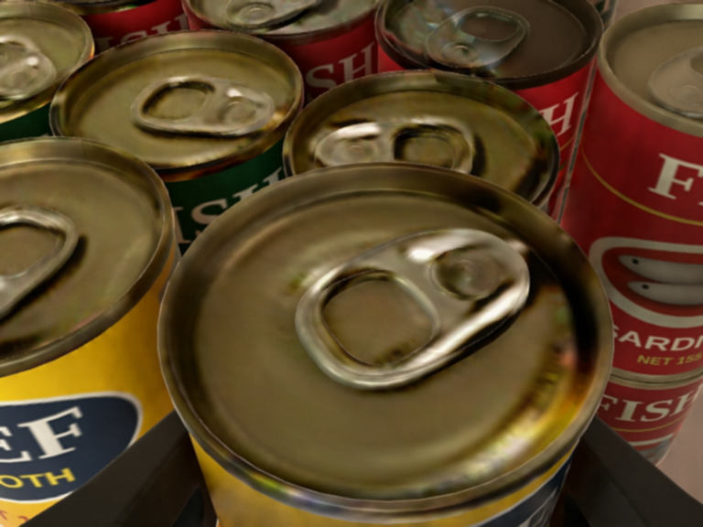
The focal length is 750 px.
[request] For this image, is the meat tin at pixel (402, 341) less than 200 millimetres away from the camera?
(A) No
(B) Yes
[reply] (B)
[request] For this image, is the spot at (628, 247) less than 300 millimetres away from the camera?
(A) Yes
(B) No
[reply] (A)
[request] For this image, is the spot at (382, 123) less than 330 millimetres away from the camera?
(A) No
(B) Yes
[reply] (B)
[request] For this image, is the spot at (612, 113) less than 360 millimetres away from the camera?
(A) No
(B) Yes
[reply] (B)
